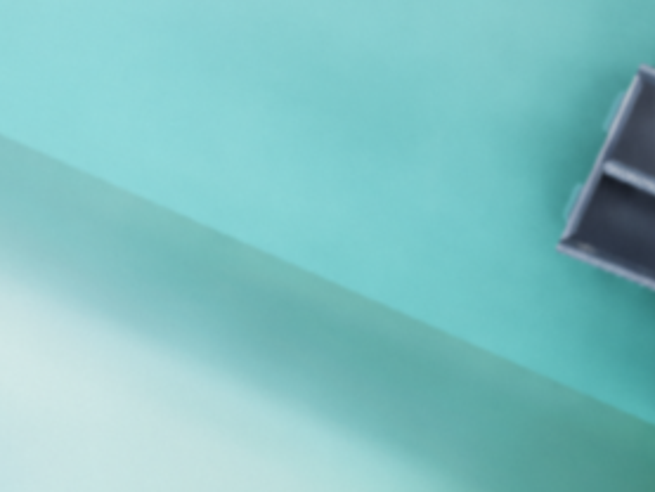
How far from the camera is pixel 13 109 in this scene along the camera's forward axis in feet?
0.875

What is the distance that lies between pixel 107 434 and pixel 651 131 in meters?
0.135

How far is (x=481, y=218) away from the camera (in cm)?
25.9

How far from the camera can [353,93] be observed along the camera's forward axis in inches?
10.19

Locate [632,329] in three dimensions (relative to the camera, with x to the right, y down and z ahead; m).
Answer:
(0.064, 0.018, 0.259)

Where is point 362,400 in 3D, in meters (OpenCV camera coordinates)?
(0.008, 0.034, 0.268)

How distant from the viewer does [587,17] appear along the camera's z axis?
252 mm

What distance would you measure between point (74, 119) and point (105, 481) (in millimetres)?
81

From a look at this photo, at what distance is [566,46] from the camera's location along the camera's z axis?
25.3cm

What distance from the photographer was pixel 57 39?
26.4 centimetres

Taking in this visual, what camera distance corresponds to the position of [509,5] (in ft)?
0.832

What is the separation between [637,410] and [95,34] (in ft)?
0.461

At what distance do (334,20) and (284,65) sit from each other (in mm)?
14

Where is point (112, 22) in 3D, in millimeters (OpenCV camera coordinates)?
(-46, -48, 262)

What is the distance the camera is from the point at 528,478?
266 millimetres

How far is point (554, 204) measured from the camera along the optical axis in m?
0.257

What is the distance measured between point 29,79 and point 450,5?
0.092 meters
